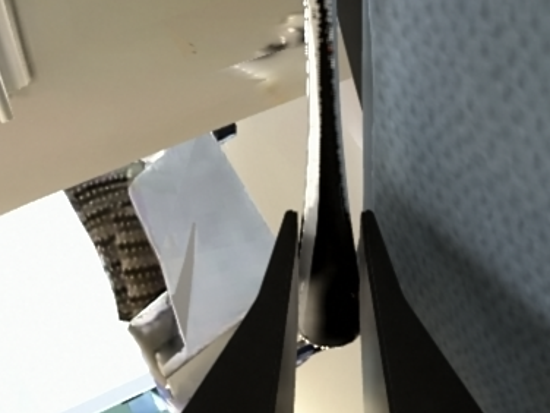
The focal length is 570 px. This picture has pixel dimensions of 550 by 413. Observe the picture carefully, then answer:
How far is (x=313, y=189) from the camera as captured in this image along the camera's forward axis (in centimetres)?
12.1

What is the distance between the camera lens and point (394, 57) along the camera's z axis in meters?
0.12

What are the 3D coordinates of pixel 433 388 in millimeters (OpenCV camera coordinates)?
(29, 34, 99)

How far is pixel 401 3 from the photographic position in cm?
11.0

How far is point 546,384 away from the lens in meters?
0.12

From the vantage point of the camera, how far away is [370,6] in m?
0.12

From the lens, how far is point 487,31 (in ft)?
0.31

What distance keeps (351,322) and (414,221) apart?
3.3cm

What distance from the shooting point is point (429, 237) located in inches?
5.39

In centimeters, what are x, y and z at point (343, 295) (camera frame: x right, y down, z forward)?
(1.7, 2.3, 14.4)

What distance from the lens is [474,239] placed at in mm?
121

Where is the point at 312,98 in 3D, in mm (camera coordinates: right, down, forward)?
(7, -20, 104)

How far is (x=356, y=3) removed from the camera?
0.15m
